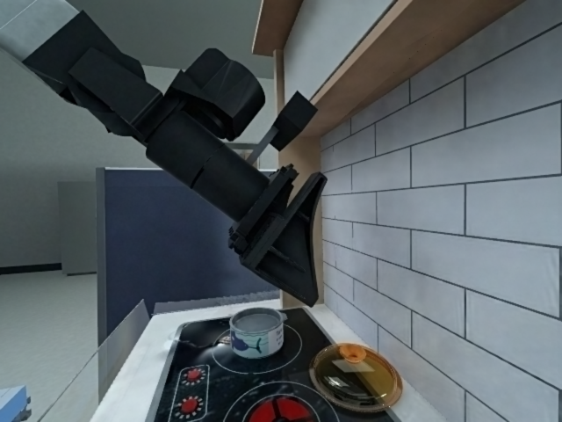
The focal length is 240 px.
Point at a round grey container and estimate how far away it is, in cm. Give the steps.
Position in the image: (255, 334)
Edges: (230, 332), (282, 332)
Span in pixels = 282 - 230 = 52 px
True span ~ 6.1 cm
Depth = focal length * true span / span in pixels = 240 * 6.1 / 52 = 28.2 cm
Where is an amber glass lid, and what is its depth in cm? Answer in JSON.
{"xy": [343, 374], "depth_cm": 21.1}
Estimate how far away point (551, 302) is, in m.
0.126
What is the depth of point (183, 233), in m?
0.542
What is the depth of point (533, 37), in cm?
12.9
